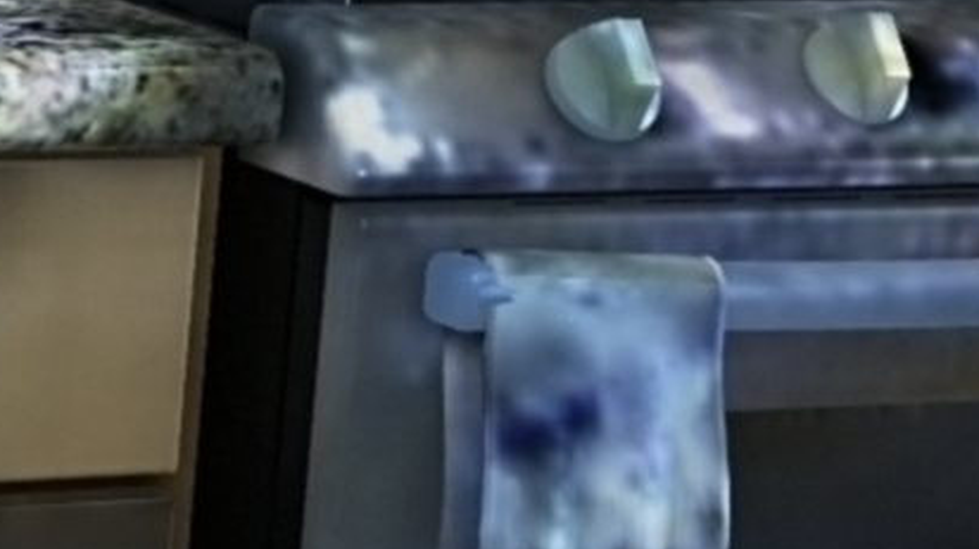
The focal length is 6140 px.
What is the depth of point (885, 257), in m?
2.52
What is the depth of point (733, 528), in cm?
250.4
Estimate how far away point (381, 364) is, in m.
2.40
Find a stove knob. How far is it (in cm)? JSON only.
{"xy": [604, 77], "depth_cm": 243.1}
